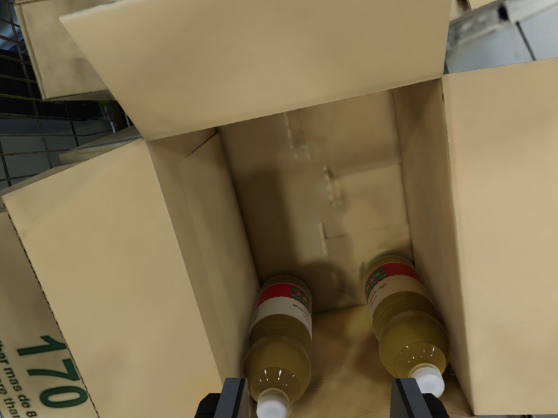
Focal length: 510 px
Query: how far the yellow oil bottle at <398, 333> from gripper fingers
I need it in meters. Answer in JSON.
Result: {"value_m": 0.378}
Query: How far back from the lens is the point at <89, 275> (meters)? Answer in JSON.
Result: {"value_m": 0.368}
Query: Give me the in-plane correction for aiming the gripper at the point at <334, 5>. I need it in meters. Answer in JSON. Count left and down as positive.
Result: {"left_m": -0.014, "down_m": -0.152}
Query: How far must the end effector move forward until its tips are level with the point at <217, 316> (meters)? Answer in JSON.
Result: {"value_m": 0.327}
Query: quick check: the point at <217, 316> left or right of the tool tip
Answer in JSON.
Result: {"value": "left"}
